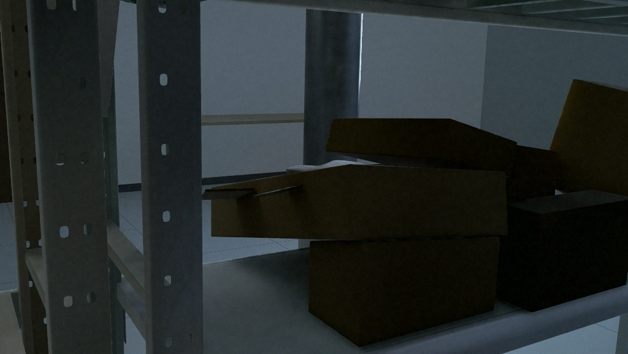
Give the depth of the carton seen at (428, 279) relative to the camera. about 73.0 centimeters
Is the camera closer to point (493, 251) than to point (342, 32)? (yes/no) yes
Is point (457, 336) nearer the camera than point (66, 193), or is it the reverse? point (66, 193)
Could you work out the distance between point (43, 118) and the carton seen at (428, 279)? about 48.1 centimeters
